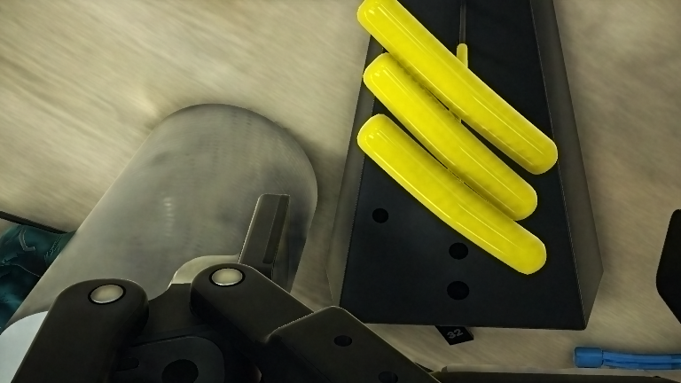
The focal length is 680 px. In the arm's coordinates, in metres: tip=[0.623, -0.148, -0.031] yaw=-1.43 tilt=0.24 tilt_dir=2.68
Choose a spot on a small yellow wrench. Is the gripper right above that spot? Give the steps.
Small yellow wrench: at (499, 238)
Spot straight below the gripper: (465, 115)
Gap right in the image ≈ 0.016 m
Gap up in the image ≈ -0.037 m
Image right, in the arm's axes = (cos(yaw), sin(yaw)) = (cos(-1.43), sin(-1.43)) = (0.140, -0.990)
Image up, in the arm's axes = (-sin(yaw), cos(yaw)) = (0.990, 0.140)
Move = gap right * image right + gap up * image up = 0.016 * (0.140, -0.990) + (-0.037) * (0.990, 0.140) = (-0.034, -0.021) m
New position = tip + move = (0.623, -0.148) + (-0.034, -0.021) = (0.589, -0.169) m
Distance to move = sqrt((-0.034)^2 + (-0.021)^2) = 0.040 m
Lined up (within 0.02 m)? 0.040 >= 0.02, so no
